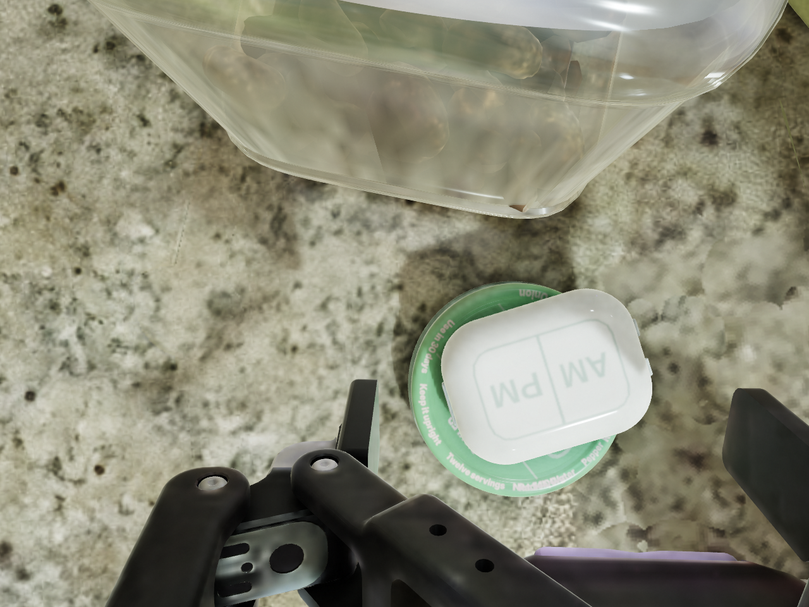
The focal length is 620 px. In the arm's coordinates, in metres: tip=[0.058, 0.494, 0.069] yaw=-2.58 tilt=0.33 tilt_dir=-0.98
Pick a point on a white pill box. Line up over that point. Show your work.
White pill box: pixel (585, 388)
Where the gripper would land: (532, 390)
Offset right in the image ≈ 0.015 m
Offset up in the image ≈ 0.001 m
Image right, in the arm's axes = (cos(yaw), sin(yaw)) = (cos(-2.58), sin(-2.58)) = (-0.846, -0.533)
Image up, in the arm's axes = (-sin(yaw), cos(yaw)) = (0.533, -0.846)
Move = offset right × image right + offset up × image up = 0.015 × (-0.846, -0.533) + 0.001 × (0.533, -0.846) = (-0.012, -0.009) m
Target = tip + move = (0.058, 0.494) + (-0.012, -0.009) = (0.046, 0.485) m
Distance to move = √((-0.012)² + (-0.009)²) = 0.015 m
Lined up to begin with (within 0.02 m)? 0.015 < 0.02, so yes
